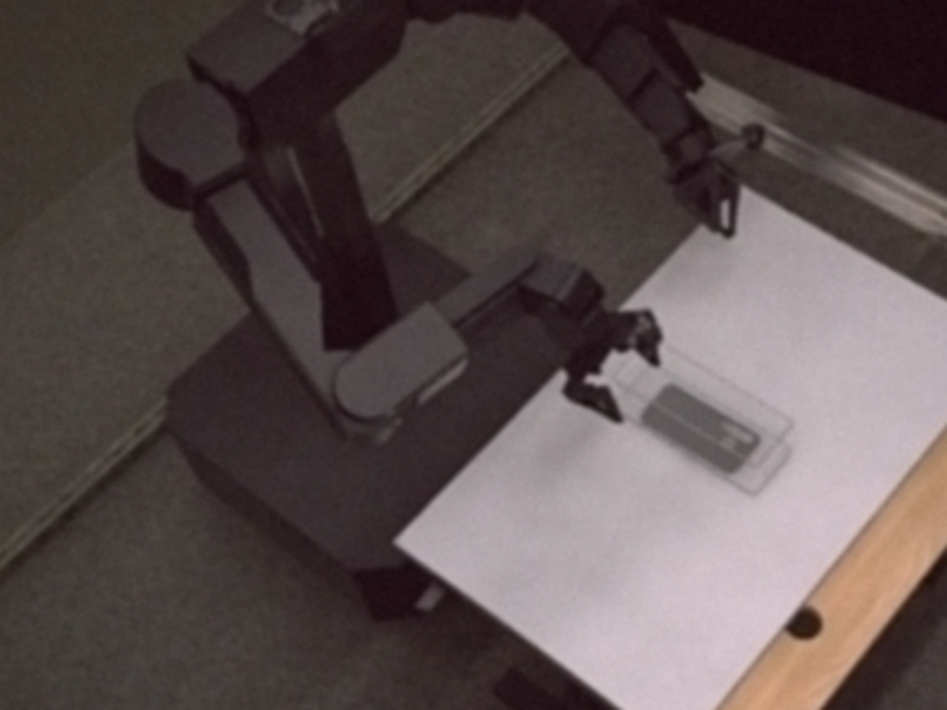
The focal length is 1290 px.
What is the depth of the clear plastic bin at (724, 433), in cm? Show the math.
Real span ≈ 11.7 cm
Edge pixels: (679, 450), (724, 378)
Span in pixels = √((724 − 679)² + (450 − 378)²) = 85 px
Distance = focal length × real span / span in pixels = 1290 × 11.7 / 85 = 177.6 cm
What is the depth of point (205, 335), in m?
2.77
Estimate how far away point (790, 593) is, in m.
1.71
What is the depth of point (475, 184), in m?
2.91
